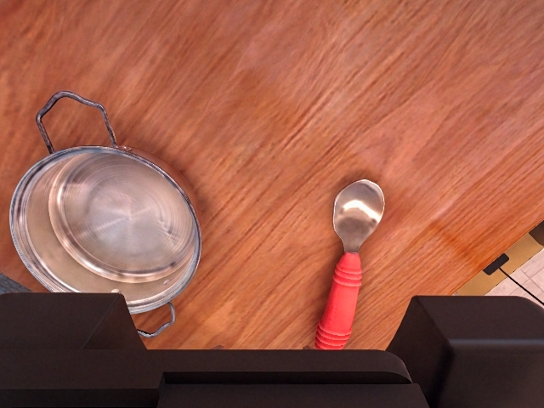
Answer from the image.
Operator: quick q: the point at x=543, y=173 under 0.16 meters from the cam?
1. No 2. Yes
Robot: 1
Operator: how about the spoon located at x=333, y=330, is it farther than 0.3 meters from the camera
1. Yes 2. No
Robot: 2
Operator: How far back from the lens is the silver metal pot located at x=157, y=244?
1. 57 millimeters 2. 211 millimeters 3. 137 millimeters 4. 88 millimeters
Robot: 2
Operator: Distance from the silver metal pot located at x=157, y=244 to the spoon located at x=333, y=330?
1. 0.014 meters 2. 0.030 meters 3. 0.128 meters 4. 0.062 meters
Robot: 3
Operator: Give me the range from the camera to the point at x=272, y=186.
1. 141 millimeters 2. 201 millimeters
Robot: 2
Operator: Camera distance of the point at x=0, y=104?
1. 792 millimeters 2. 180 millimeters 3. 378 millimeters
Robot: 2
